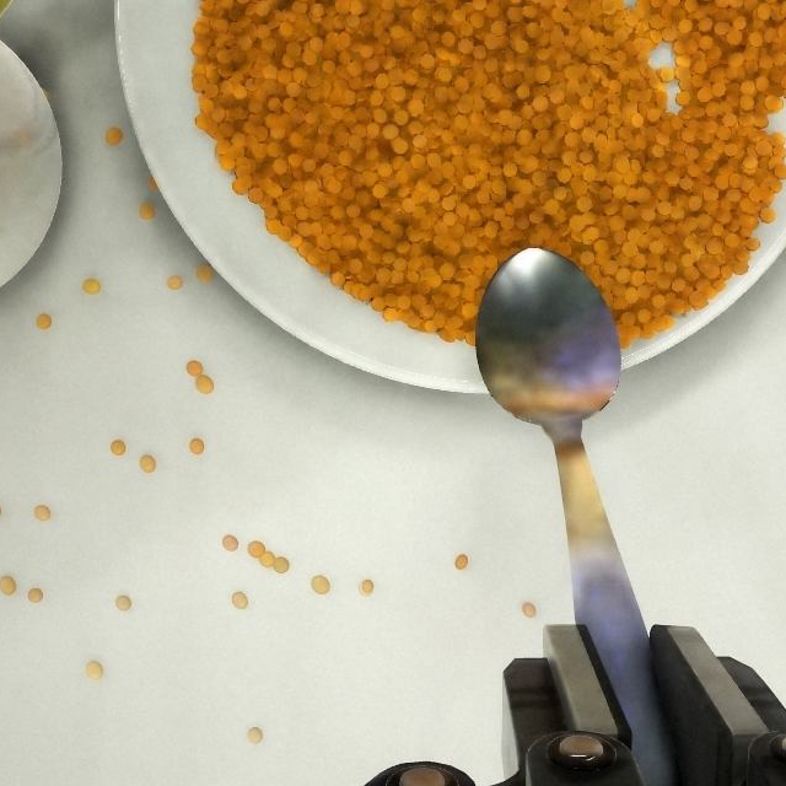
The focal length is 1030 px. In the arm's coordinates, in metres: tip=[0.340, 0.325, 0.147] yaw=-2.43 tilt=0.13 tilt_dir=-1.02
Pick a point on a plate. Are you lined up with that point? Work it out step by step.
Plate: pixel (323, 307)
Where the gripper would land: (515, 540)
Error right in the picture ~ -0.051 m
Error up in the picture ~ 0.064 m
Picture right, in the arm's axes = (cos(yaw), sin(yaw)) = (cos(-2.43), sin(-2.43)) = (-0.757, -0.653)
Picture up, in the arm's axes = (-sin(yaw), cos(yaw)) = (0.653, -0.757)
Move = error right * picture right + error up * picture up = -0.051 * (-0.757, -0.653) + 0.064 * (0.653, -0.757) = (0.080, -0.015) m
Target = tip + move = (0.340, 0.325) + (0.080, -0.015) = (0.420, 0.310) m
Distance to move = sqrt(0.080**2 + (-0.015)**2) = 0.081 m
Lined up (within 0.02 m)? 0.081 >= 0.02, so no
